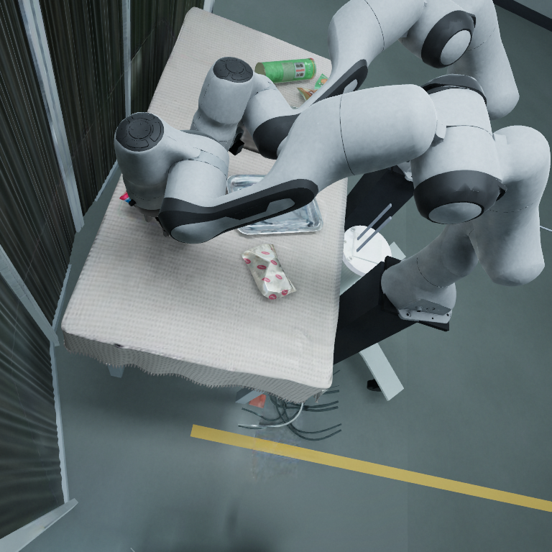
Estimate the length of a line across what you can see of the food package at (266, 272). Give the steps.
Physical size ≈ 7.4 cm
Endpoints: (254, 279), (281, 265)
Size in pixels = √((281 − 254)² + (279 − 265)²) = 30 px
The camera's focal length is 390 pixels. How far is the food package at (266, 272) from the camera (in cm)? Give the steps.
Distance = focal length × physical size ÷ size in pixels = 390 × 7.4 ÷ 30 = 96.2 cm
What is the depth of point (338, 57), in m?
0.734
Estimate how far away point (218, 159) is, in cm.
63.3
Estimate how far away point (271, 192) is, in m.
0.545
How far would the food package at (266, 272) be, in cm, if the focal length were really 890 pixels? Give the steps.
Distance = focal length × physical size ÷ size in pixels = 890 × 7.4 ÷ 30 = 219.5 cm
